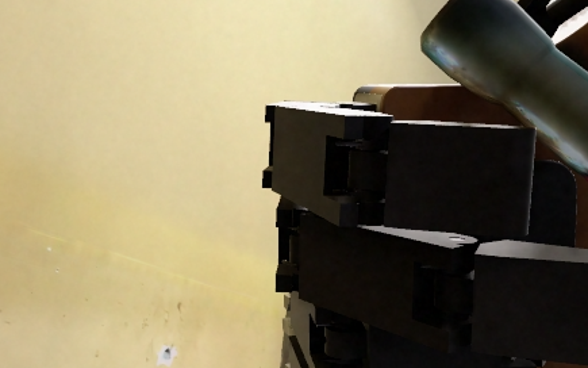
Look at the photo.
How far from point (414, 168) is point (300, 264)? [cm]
6.1cm
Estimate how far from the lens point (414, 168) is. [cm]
14.8cm
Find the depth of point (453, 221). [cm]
14.8cm
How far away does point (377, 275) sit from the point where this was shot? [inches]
6.9in
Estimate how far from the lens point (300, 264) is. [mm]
197mm
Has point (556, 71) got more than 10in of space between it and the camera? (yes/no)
No
